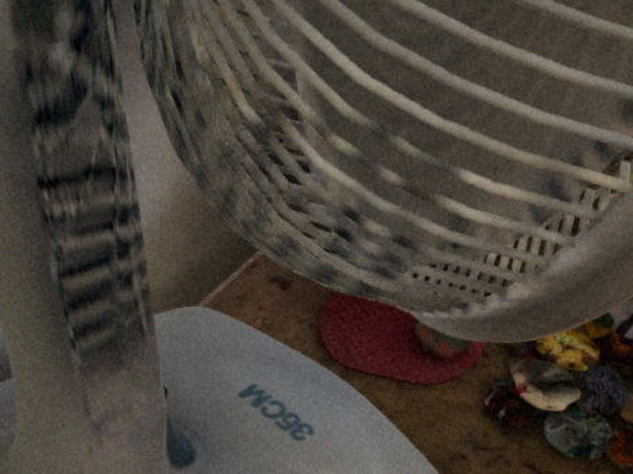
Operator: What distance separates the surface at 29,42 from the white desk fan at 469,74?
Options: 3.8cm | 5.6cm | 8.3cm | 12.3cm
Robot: 12.3cm
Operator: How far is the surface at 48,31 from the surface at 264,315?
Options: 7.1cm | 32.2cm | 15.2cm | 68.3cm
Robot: 32.2cm
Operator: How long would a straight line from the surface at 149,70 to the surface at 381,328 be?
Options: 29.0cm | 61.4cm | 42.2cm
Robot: 29.0cm
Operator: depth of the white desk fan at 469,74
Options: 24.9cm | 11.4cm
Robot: 24.9cm
